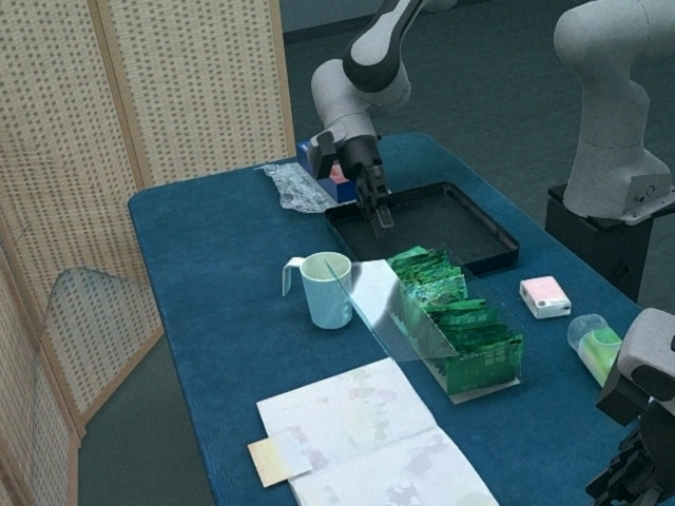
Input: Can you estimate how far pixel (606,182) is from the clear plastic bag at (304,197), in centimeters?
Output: 58 cm
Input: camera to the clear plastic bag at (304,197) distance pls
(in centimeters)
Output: 150 cm
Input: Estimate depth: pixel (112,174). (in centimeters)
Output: 197 cm
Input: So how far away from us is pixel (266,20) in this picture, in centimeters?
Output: 208 cm
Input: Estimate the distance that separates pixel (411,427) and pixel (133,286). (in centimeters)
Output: 133 cm
